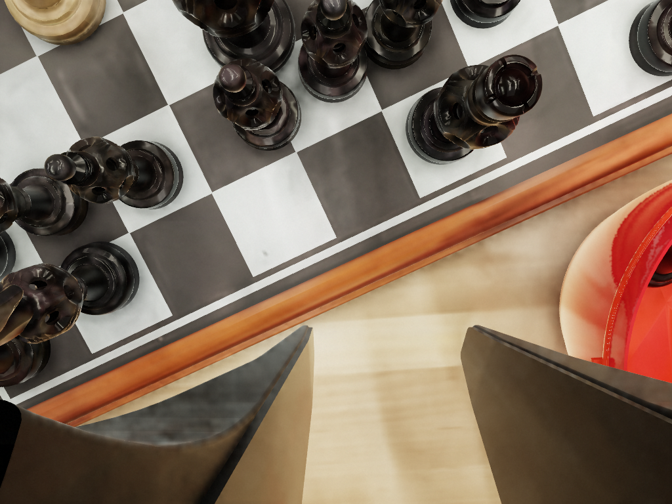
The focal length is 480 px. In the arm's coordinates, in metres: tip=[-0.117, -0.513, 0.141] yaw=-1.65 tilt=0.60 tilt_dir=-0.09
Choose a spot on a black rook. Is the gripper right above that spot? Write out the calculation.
Black rook: at (461, 111)
Spot straight below the gripper: (363, 274)
Gap right in the image ~ 0.028 m
Gap up in the image ~ 0.062 m
Image right, in the arm's axes = (cos(yaw), sin(yaw)) = (cos(-1.65), sin(-1.65)) = (-0.079, -0.997)
Image up, in the arm's axes = (-sin(yaw), cos(yaw)) = (0.997, -0.079)
Move = gap right * image right + gap up * image up = 0.028 * (-0.079, -0.997) + 0.062 * (0.997, -0.079) = (0.060, -0.033) m
New position = tip + move = (-0.117, -0.513) + (0.060, -0.033) = (-0.057, -0.546) m
Distance to move = sqrt(0.060**2 + (-0.033)**2) = 0.068 m
Lined up (within 0.02 m)? 0.068 >= 0.02, so no
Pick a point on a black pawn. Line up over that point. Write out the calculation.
Black pawn: at (270, 121)
Spot straight below the gripper: (363, 274)
Gap right in the image ~ -0.035 m
Gap up in the image ~ 0.059 m
Image right, in the arm's axes = (cos(yaw), sin(yaw)) = (cos(-1.65), sin(-1.65)) = (-0.079, -0.997)
Image up, in the arm's axes = (-sin(yaw), cos(yaw)) = (0.997, -0.079)
Move = gap right * image right + gap up * image up = -0.035 * (-0.079, -0.997) + 0.059 * (0.997, -0.079) = (0.062, 0.030) m
New position = tip + move = (-0.117, -0.513) + (0.062, 0.030) = (-0.055, -0.483) m
Distance to move = sqrt(0.062**2 + 0.030**2) = 0.069 m
Lined up before moving (within 0.02 m)? 0.069 >= 0.02, so no
